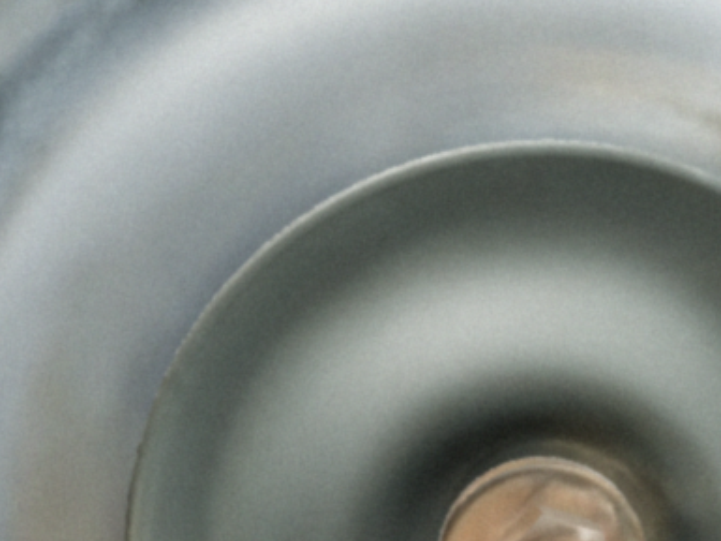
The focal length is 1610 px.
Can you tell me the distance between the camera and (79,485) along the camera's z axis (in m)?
0.139

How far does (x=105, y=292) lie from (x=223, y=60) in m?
0.022

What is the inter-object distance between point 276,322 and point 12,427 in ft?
0.087

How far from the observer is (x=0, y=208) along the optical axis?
0.456 feet

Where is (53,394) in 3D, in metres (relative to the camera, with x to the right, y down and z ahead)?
(-0.027, 0.011, 0.138)

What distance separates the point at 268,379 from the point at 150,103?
2.6 centimetres

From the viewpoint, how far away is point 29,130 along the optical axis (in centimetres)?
13.7

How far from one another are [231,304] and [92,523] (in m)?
0.025

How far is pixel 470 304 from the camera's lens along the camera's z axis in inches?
5.13

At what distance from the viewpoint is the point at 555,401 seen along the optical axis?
0.129 meters

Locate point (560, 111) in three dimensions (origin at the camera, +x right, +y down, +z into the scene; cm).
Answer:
(1.7, -1.3, 13.6)

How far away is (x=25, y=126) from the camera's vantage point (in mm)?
137

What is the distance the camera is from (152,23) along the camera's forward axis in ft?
0.449

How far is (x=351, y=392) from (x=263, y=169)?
2.1 centimetres

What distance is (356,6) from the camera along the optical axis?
135mm

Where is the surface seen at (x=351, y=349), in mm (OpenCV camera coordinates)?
(-1, 6, 131)

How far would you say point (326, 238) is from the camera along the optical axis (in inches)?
5.09
